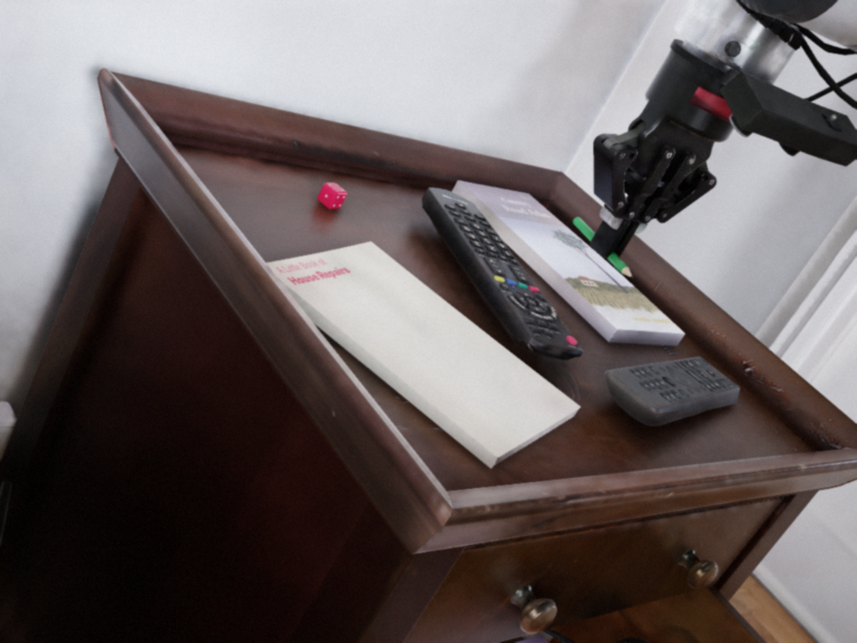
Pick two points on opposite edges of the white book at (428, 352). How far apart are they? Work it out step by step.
Real size ≈ 18.8 cm
Opposite edges: (304, 255), (537, 438)
Apparent size = √((537 − 304)² + (438 − 255)²) = 296 px
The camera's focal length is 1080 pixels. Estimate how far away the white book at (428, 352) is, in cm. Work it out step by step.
Depth = focal length × real size ÷ apparent size = 1080 × 18.8 ÷ 296 = 68.6 cm
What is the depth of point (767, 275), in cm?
208.0
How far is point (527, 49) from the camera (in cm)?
100.4
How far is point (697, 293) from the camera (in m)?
0.96
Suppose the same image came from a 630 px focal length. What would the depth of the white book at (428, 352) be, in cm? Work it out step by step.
Depth = focal length × real size ÷ apparent size = 630 × 18.8 ÷ 296 = 40.0 cm
